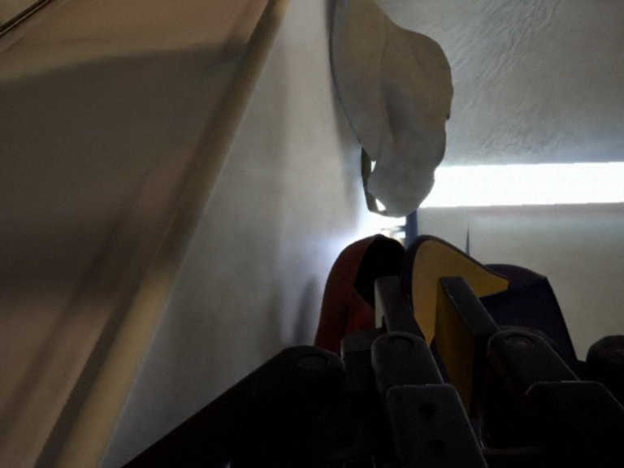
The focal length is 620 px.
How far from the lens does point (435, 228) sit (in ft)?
2.62

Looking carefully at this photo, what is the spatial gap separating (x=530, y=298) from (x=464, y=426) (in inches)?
10.38

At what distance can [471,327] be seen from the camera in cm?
14.1

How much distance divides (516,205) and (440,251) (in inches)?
25.24

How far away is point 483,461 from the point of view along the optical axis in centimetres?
8.6

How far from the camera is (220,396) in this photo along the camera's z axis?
0.11 metres

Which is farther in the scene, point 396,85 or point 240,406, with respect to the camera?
point 396,85

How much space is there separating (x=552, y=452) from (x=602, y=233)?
0.73m

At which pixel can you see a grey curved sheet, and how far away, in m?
(402, 95), 0.488 m

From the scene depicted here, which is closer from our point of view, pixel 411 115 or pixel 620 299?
pixel 411 115

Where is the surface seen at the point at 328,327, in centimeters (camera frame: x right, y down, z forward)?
(0.7, 3.7, 24.5)

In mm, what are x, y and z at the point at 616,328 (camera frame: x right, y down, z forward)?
(308, 96, 625)

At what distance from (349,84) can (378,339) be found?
34.6 centimetres

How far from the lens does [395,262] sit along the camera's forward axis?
32.6cm

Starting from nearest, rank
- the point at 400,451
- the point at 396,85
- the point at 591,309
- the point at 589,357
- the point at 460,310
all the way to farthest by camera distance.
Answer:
the point at 400,451 → the point at 589,357 → the point at 460,310 → the point at 396,85 → the point at 591,309

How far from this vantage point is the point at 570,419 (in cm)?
9.4

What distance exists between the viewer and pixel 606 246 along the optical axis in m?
0.73

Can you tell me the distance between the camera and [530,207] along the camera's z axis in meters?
0.81
